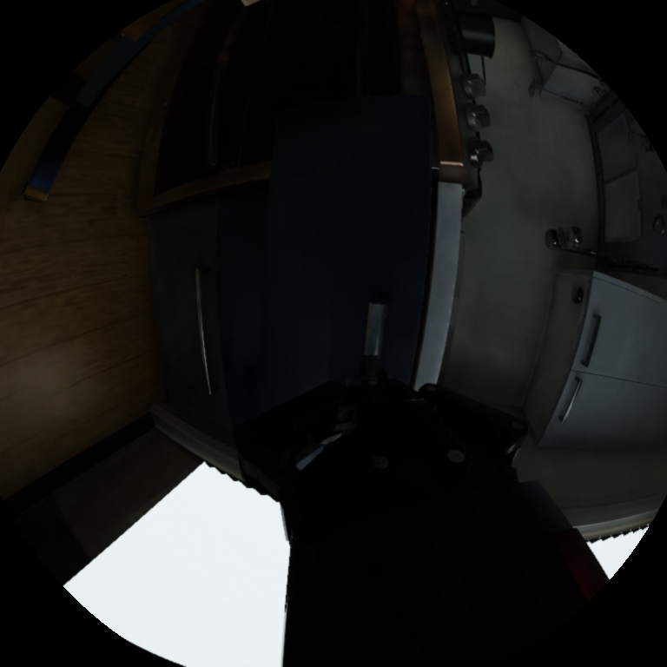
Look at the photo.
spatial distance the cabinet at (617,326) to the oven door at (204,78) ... 1.414 m
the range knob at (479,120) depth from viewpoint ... 0.245 m
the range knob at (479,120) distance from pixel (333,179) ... 0.296 m
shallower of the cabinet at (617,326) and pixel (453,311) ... the cabinet at (617,326)
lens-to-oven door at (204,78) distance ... 0.363 m
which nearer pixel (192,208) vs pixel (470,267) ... pixel (192,208)
